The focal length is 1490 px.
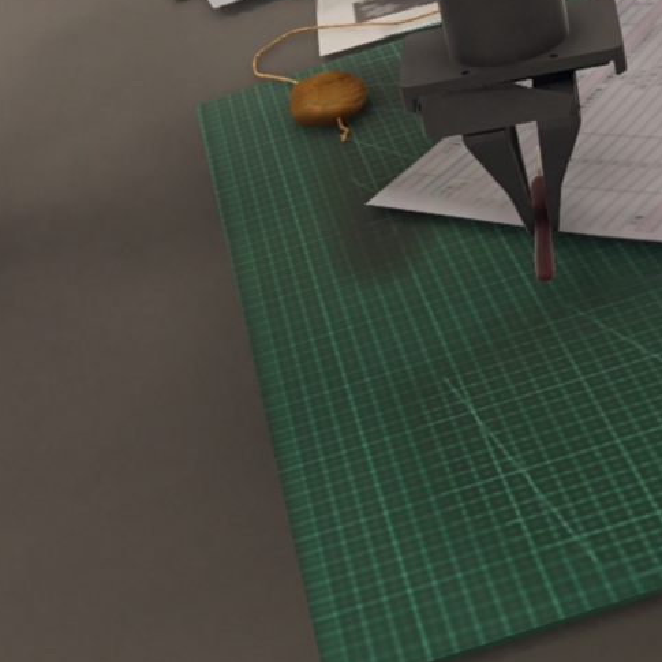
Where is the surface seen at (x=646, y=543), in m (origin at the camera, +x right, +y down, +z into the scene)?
(0.119, 0.080, 0.563)

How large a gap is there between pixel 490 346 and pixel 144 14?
2.163 ft

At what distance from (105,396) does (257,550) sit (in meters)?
0.17

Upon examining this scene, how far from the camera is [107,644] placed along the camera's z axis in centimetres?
60.6

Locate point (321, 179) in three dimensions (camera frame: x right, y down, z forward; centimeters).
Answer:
(-0.6, -9.1, 89.9)

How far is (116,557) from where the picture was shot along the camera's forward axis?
25.66 inches

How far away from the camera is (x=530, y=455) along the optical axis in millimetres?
626

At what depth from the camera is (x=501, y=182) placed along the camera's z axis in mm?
708

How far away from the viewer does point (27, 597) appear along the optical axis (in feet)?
2.12

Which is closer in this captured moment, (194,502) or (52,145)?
(194,502)

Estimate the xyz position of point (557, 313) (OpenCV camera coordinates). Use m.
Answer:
(0.108, -0.008, 0.711)

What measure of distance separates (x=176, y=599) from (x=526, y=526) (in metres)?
0.15

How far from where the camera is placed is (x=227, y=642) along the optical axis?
1.930 ft

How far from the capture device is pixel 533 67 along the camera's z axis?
665mm

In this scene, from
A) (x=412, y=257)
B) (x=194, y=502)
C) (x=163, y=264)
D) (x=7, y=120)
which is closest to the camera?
(x=194, y=502)

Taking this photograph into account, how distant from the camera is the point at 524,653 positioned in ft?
1.78

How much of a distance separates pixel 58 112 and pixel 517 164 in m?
0.51

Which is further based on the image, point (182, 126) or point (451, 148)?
point (182, 126)

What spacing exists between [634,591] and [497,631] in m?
0.05

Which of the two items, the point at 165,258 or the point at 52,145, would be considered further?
the point at 52,145

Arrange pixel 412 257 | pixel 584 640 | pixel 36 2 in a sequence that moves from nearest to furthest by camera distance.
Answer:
pixel 584 640 < pixel 412 257 < pixel 36 2

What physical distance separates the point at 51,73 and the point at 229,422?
56.7 centimetres

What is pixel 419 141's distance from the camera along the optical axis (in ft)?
2.98
